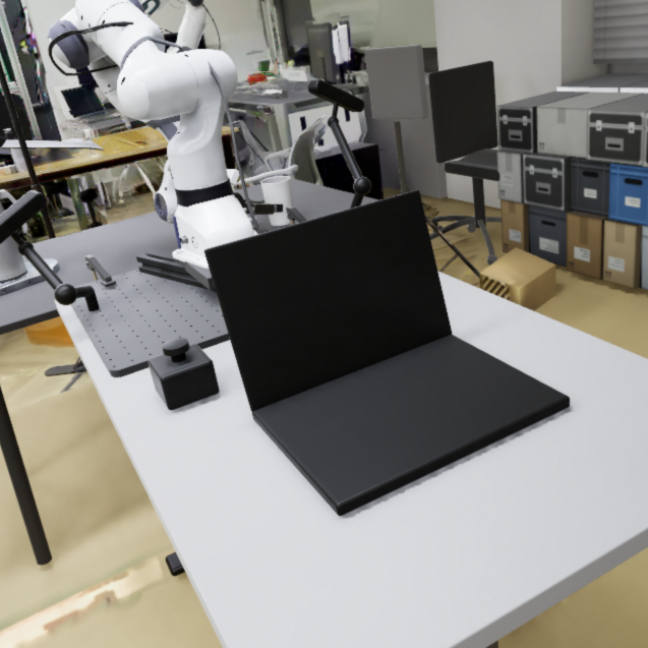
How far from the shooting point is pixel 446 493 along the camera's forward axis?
0.76m

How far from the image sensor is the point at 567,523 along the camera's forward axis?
69.7cm

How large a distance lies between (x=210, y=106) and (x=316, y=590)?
994mm

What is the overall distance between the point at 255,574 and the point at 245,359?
1.043 feet

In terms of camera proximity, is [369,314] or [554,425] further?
[369,314]

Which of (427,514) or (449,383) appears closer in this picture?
(427,514)

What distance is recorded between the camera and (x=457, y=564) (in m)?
0.67

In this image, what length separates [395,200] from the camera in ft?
3.33

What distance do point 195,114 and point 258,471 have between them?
81.1 cm

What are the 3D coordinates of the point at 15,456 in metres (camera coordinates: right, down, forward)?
(-0.767, 0.329, 1.748)

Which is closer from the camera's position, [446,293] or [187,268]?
[446,293]

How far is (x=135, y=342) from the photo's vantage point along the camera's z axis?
122.5 centimetres

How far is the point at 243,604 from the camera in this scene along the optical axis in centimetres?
66.3

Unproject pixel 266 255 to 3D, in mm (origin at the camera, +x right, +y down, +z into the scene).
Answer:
(-78, -92, 941)

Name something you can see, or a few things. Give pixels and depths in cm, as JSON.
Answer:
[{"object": "emergency stop box", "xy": [180, 372], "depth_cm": 99.9}, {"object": "laptop", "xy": [394, 384], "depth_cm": 96.1}]

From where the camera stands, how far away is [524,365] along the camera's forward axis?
3.247 ft

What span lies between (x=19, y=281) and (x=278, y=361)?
108.7cm

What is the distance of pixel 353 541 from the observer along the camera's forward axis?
71.8 cm
